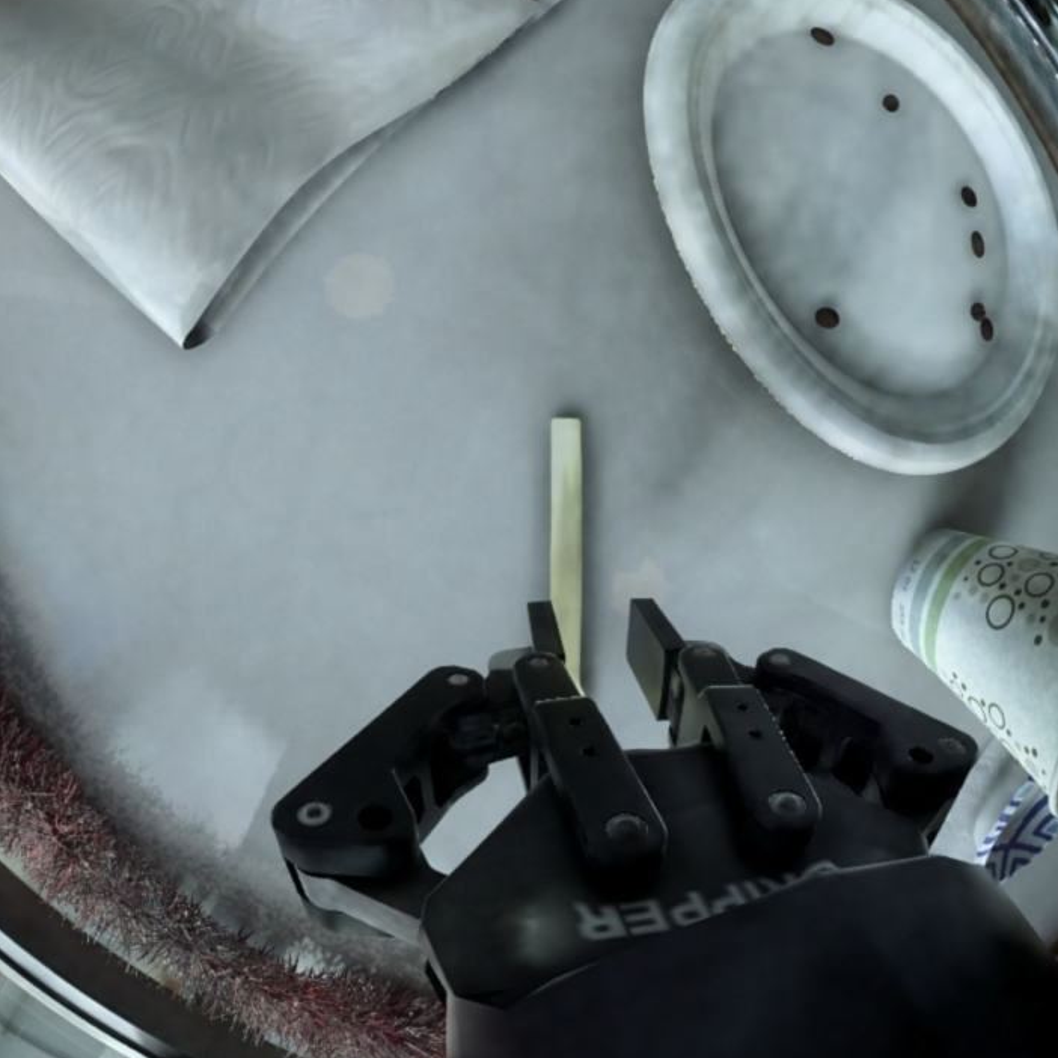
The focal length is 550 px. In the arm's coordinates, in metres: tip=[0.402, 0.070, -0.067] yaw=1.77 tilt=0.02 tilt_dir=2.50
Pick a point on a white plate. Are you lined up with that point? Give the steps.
White plate: pixel (746, 169)
Going straight down, the gripper lands at: (581, 612)
Gap right in the picture ≈ 0.064 m
Gap up in the picture ≈ 0.159 m
Picture right, in the arm's axes = (cos(yaw), sin(yaw)) = (cos(1.77), sin(1.77)) = (-0.198, 0.980)
Picture up, in the arm's axes = (-sin(yaw), cos(yaw)) = (-0.980, -0.198)
Move = gap right × picture right + gap up × picture up = 0.064 × (-0.198, 0.980) + 0.159 × (-0.980, -0.198) = (-0.168, 0.031) m
Target = tip + move = (0.402, 0.070) + (-0.168, 0.031) = (0.234, 0.101) m
Distance to move = √((-0.168)² + 0.031²) = 0.171 m
Lined up (within 0.02 m)? 0.171 ≥ 0.02, so no
